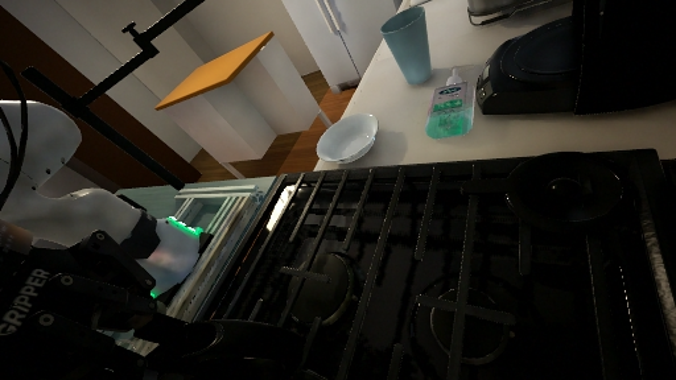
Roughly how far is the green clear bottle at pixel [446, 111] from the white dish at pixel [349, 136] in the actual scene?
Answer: 21.3cm.
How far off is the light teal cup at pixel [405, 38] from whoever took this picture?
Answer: 52.6cm.
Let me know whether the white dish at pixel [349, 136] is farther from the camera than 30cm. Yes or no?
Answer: Yes.
